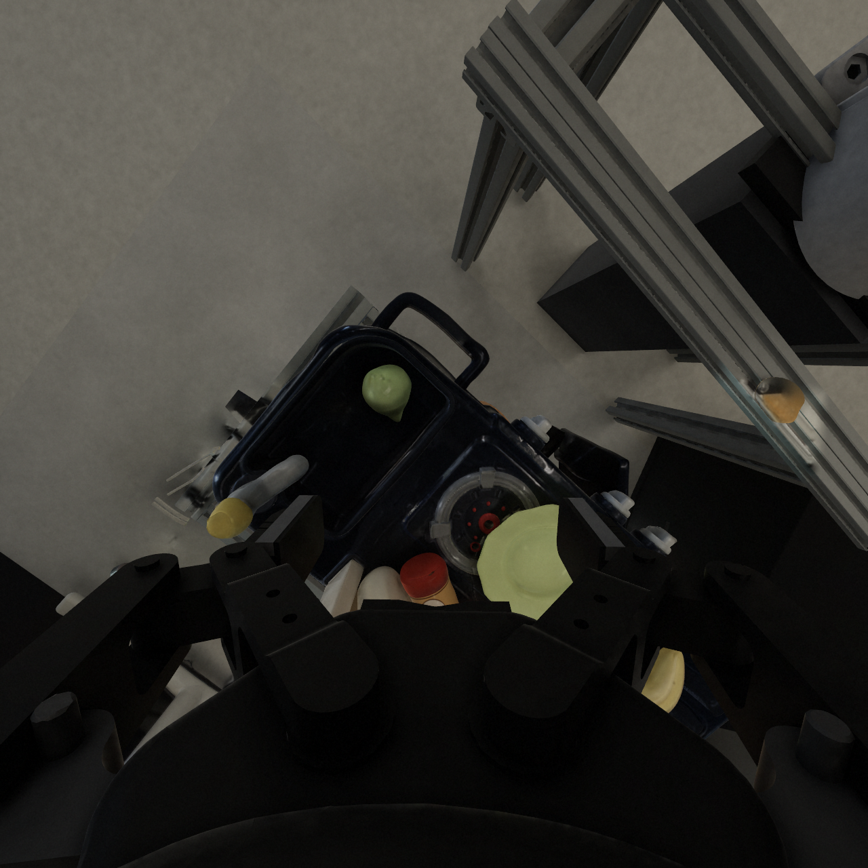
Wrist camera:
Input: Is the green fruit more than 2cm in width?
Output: yes
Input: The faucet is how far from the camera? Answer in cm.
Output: approximately 25.3cm
